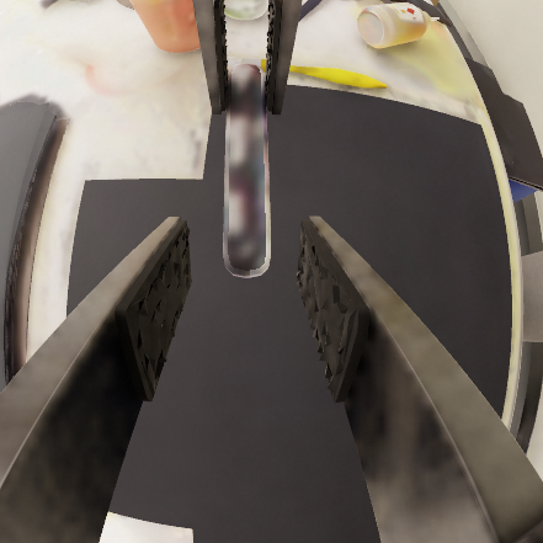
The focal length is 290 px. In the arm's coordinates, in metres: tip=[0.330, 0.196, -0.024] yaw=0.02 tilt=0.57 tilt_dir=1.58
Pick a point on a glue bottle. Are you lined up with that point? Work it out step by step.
Glue bottle: pixel (386, 22)
Where the gripper would land: (244, 259)
Error right in the picture ~ 0.176 m
Error up in the picture ~ 0.307 m
Picture right, in the arm's axes = (cos(yaw), sin(yaw)) = (cos(0.02), sin(0.02)) = (1.000, 0.020)
Picture up, in the arm's axes = (-sin(yaw), cos(yaw)) = (-0.020, 1.000)
Move = error right * picture right + error up * picture up = 0.176 * (1.000, 0.020) + 0.307 * (-0.020, 1.000) = (0.170, 0.311) m
New position = tip + move = (0.330, 0.196) + (0.170, 0.311) = (0.500, 0.507) m
Length of the move = sqrt(0.170**2 + 0.311**2) = 0.354 m
Lined up (within 0.02 m)? 0.354 >= 0.02, so no
